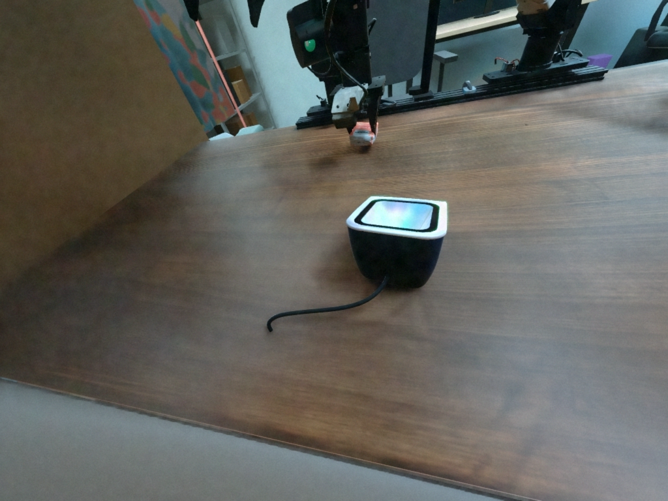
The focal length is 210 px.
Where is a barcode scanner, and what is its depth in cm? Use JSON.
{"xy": [393, 222], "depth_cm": 24.4}
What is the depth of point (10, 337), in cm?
30.4
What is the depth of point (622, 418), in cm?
14.1
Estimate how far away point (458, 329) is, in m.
0.196
